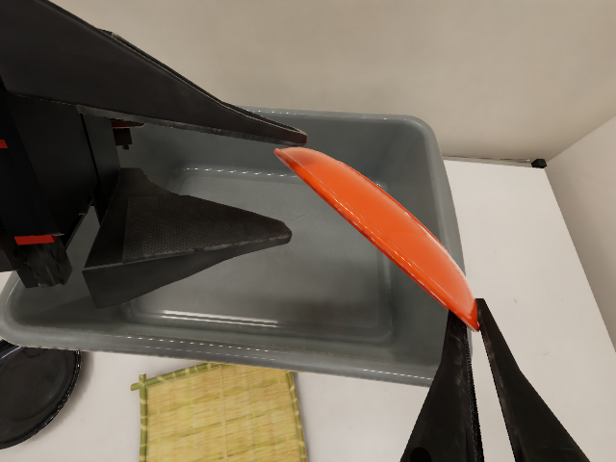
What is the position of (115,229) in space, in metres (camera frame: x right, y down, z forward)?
(-0.081, -0.001, 0.098)

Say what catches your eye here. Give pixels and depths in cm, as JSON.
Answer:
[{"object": "orange plate", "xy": [348, 187], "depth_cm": 8.9}]

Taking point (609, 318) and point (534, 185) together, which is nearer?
point (609, 318)

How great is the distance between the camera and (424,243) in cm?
8.6

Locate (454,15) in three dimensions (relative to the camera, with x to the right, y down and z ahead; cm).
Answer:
(20.3, -29.7, 32.2)

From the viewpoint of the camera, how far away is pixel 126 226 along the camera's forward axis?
0.098m

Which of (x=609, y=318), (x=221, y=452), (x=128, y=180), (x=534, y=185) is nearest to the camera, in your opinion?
(x=128, y=180)

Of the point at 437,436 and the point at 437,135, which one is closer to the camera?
the point at 437,436

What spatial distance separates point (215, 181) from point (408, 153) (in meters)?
0.383

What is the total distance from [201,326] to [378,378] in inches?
11.12

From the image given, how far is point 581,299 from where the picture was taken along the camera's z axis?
0.410 m

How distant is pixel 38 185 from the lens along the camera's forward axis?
2.46 inches

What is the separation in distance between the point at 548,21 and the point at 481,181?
0.877ft

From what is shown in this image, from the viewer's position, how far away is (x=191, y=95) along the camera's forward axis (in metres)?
0.066

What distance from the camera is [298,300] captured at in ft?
1.305

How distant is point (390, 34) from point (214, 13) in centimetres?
26.6

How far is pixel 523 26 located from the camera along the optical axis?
32.4cm

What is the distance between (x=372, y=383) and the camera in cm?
35.4
